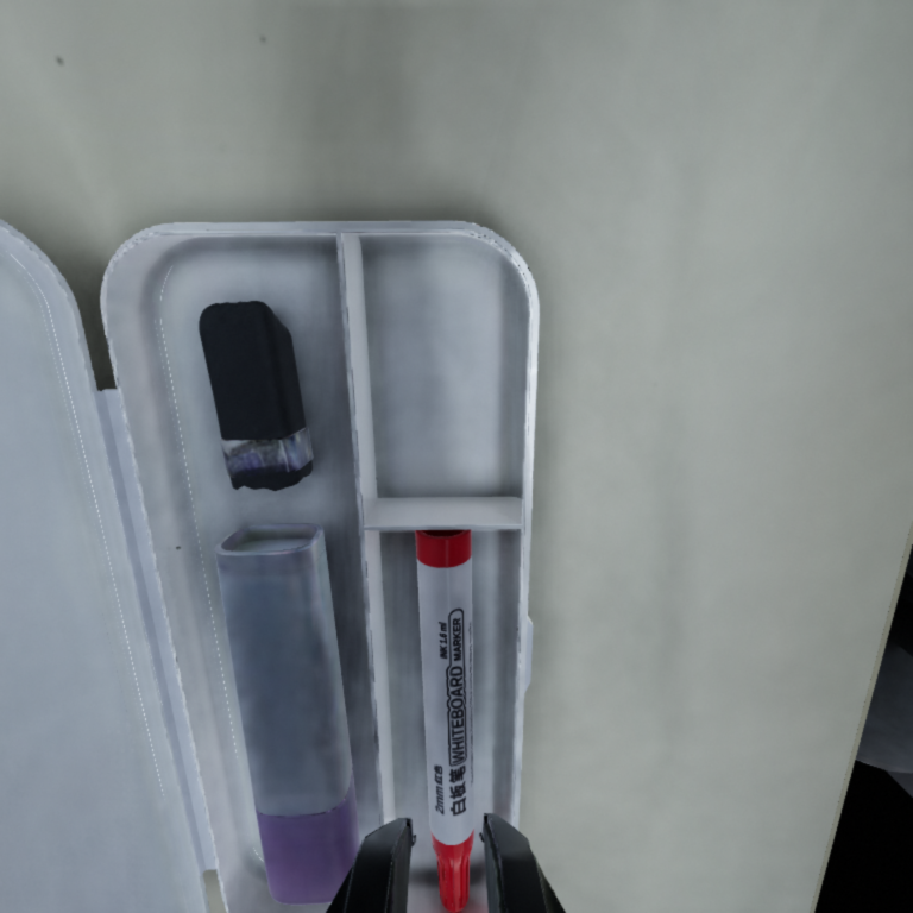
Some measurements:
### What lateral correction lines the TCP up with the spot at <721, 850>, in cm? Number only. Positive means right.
9.5

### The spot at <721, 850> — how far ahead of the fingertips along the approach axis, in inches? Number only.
1.9

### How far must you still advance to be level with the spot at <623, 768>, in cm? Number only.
3.4

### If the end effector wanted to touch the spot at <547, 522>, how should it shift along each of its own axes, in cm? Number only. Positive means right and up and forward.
(2.7, 7.5, 0.6)

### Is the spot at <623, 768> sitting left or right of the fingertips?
right

